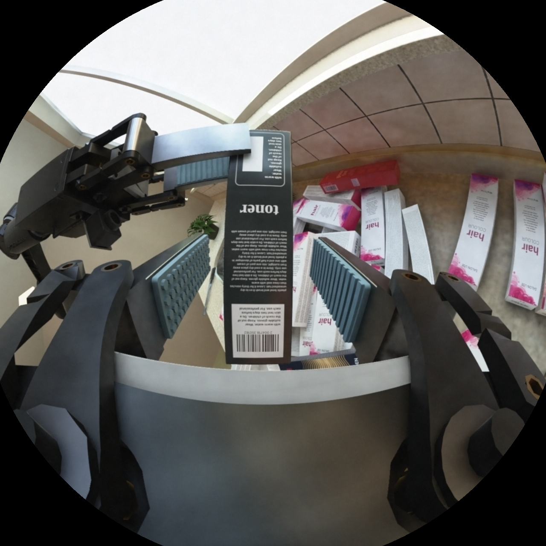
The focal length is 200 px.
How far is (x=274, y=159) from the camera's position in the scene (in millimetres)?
114

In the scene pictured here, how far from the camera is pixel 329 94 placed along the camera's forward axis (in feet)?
0.722

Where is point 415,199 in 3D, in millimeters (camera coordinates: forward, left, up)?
(274, -246, 126)

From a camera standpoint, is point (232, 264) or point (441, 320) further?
point (232, 264)

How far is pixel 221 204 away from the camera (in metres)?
1.397

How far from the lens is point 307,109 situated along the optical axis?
276 millimetres

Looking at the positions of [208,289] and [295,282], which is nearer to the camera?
[295,282]

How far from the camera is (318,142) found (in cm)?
37.1

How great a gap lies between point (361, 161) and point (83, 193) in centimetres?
44.1

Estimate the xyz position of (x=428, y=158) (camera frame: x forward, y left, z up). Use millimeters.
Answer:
(225, -255, 187)

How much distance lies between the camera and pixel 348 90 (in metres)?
0.195

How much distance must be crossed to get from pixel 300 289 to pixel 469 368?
321 mm

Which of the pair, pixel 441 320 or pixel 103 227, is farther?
pixel 103 227

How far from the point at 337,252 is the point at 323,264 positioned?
12 mm

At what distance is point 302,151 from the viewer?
43.8 cm

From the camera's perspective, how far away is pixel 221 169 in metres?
0.139

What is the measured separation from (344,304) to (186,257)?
61 millimetres
